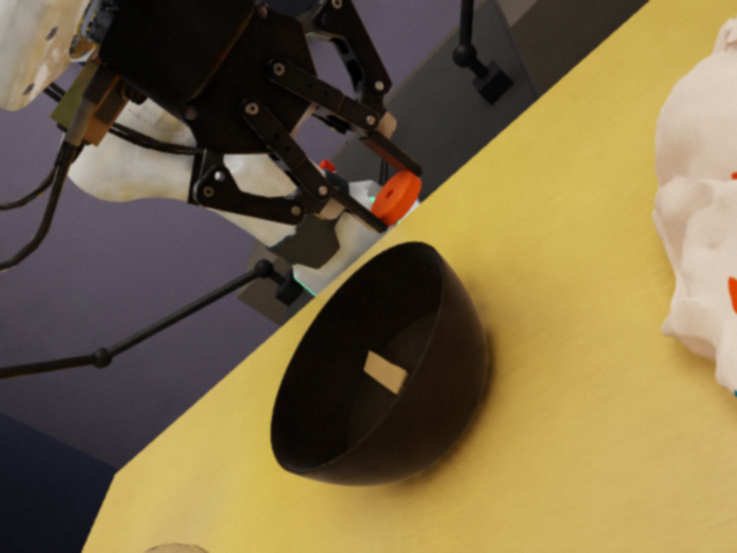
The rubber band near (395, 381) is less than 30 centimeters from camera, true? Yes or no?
No.
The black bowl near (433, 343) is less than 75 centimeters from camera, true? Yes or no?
Yes.
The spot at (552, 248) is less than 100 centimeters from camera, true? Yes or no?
Yes.
